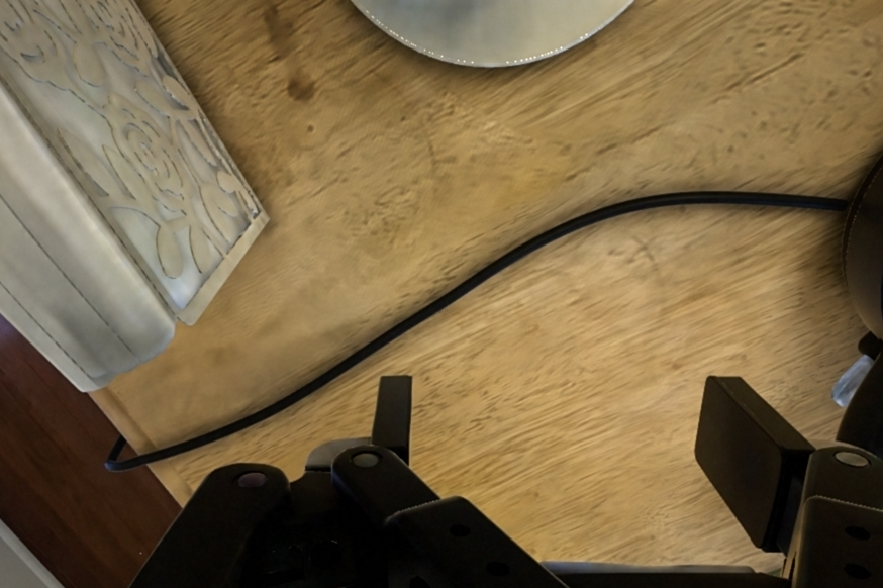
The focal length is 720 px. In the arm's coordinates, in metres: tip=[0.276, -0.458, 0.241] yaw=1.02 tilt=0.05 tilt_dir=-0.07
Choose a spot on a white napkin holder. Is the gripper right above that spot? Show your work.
White napkin holder: at (60, 79)
Where the gripper would land: (469, 201)
Error right in the picture ≈ -0.143 m
Error up in the picture ≈ 0.067 m
Picture right, in the arm's axes = (cos(yaw), sin(yaw)) = (cos(1.02), sin(1.02)) = (0.523, 0.852)
Picture up, in the arm's axes = (-sin(yaw), cos(yaw)) = (-0.852, 0.523)
Move = error right × picture right + error up × picture up = -0.143 × (0.523, 0.852) + 0.067 × (-0.852, 0.523) = (-0.132, -0.087) m
Goal = tip + move = (0.276, -0.458) + (-0.132, -0.087) = (0.144, -0.545) m
Distance to move = √((-0.132)² + (-0.087)²) = 0.158 m
Lined up (within 0.02 m)? 0.158 ≥ 0.02, so no
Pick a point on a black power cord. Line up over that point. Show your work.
Black power cord: at (689, 195)
Where the gripper would land: (469, 201)
Error right in the picture ≈ 0.107 m
Error up in the picture ≈ 0.005 m
Picture right, in the arm's axes = (cos(yaw), sin(yaw)) = (cos(1.02), sin(1.02)) = (0.523, 0.852)
Picture up, in the arm's axes = (-sin(yaw), cos(yaw)) = (-0.852, 0.523)
Move = error right × picture right + error up × picture up = 0.107 × (0.523, 0.852) + 0.005 × (-0.852, 0.523) = (0.052, 0.094) m
Goal = tip + move = (0.276, -0.458) + (0.052, 0.094) = (0.328, -0.364) m
Distance to move = √(0.052² + 0.094²) = 0.107 m
Lined up before the move (within 0.02 m)? 0.107 ≥ 0.02, so no
